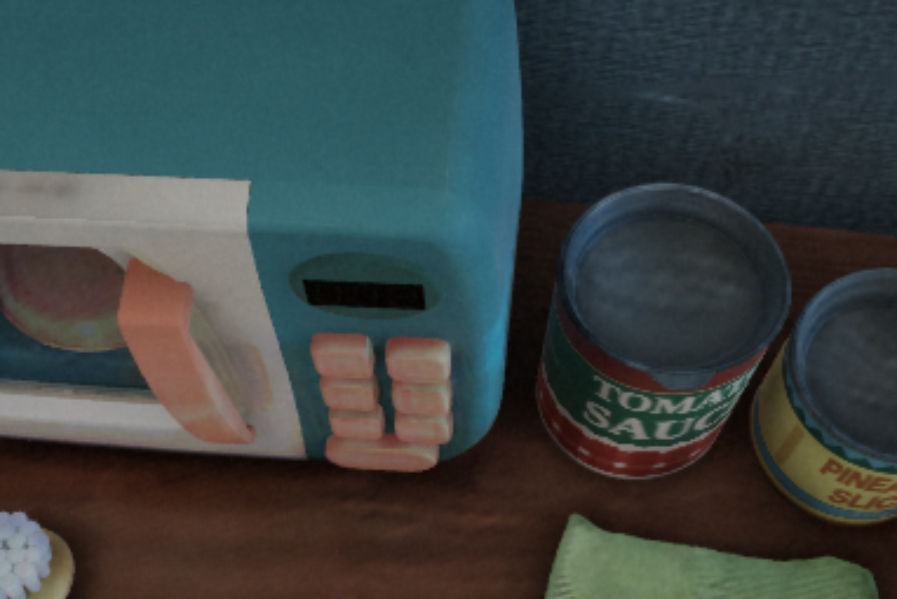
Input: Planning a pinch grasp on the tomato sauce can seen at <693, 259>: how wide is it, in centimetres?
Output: 6.7
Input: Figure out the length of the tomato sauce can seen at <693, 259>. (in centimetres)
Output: 10.0
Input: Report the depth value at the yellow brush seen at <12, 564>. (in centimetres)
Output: 37.9
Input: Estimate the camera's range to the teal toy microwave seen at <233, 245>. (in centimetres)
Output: 28.7
